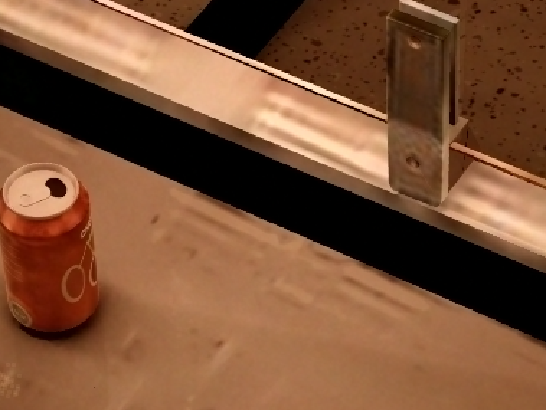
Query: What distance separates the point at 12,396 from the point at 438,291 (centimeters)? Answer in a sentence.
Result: A string stretched from the point at 12,396 to the point at 438,291 would measure 46 centimetres.
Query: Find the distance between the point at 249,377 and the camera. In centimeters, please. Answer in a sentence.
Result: The point at 249,377 is at a depth of 203 centimetres.
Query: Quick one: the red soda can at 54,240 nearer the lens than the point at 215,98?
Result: yep
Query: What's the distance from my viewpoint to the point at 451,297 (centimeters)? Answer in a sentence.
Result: The point at 451,297 lies at roughly 235 centimetres from the camera.
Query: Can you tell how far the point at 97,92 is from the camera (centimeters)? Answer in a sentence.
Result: From where the picture was taken, the point at 97,92 is about 243 centimetres away.
